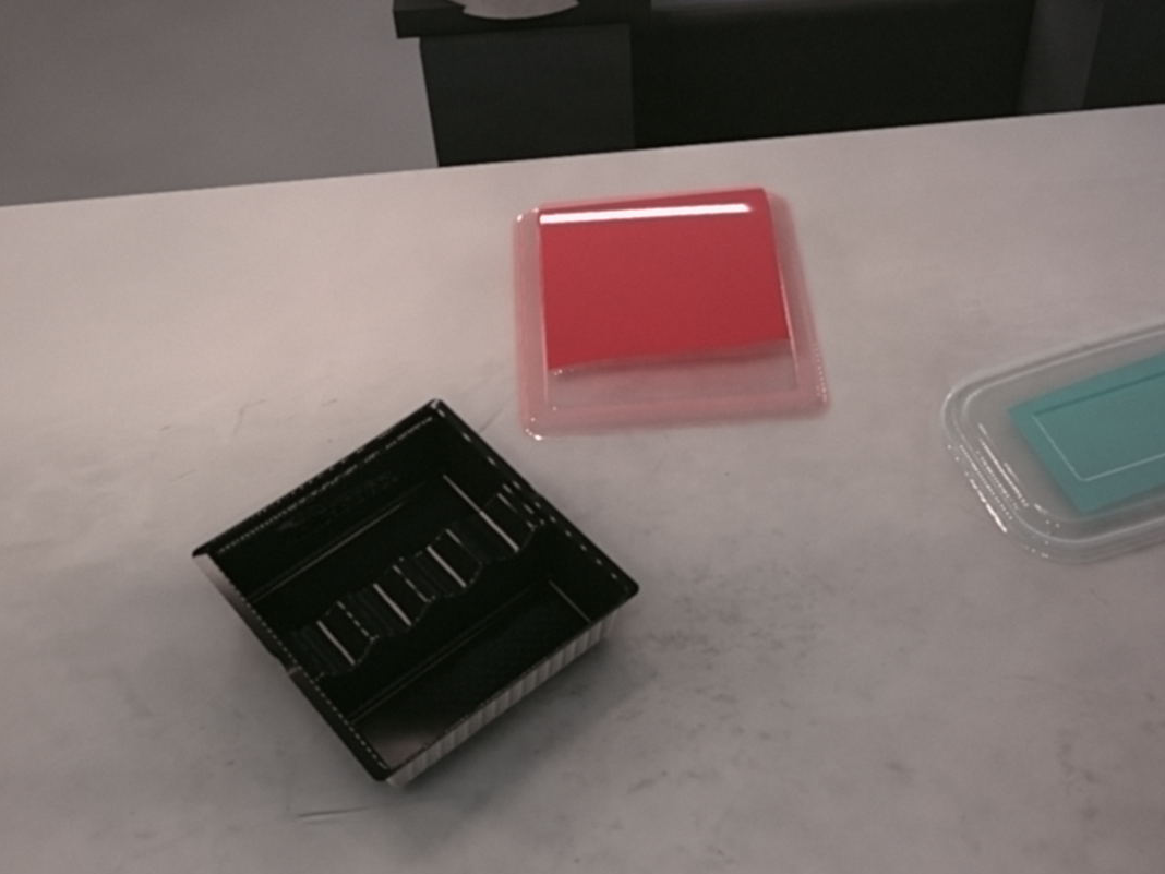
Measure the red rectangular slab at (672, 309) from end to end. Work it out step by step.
True size ≈ 16.1 cm
Edge pixels: (513, 321), (810, 300)
Size in the image = √((810 − 513)² + (321 − 300)²) = 298 px
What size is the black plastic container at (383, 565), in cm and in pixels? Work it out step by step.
True size ≈ 14.5 cm
Edge pixels: (291, 680), (531, 485)
Size in the image = √((531 − 291)² + (680 − 485)²) = 309 px
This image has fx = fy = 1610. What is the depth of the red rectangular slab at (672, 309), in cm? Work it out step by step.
Distance = focal length × true size / size in the image = 1610 × 16.1 / 298 = 87.0 cm
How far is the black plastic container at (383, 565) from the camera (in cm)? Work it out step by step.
Distance = focal length × true size / size in the image = 1610 × 14.5 / 309 = 75.6 cm
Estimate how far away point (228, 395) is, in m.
0.873
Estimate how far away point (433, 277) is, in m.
0.920
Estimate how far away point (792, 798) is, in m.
0.687
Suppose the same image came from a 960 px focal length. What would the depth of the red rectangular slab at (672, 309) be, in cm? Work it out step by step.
Distance = focal length × true size / size in the image = 960 × 16.1 / 298 = 51.9 cm
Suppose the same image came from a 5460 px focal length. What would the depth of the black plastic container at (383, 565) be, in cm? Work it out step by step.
Distance = focal length × true size / size in the image = 5460 × 14.5 / 309 = 256.2 cm
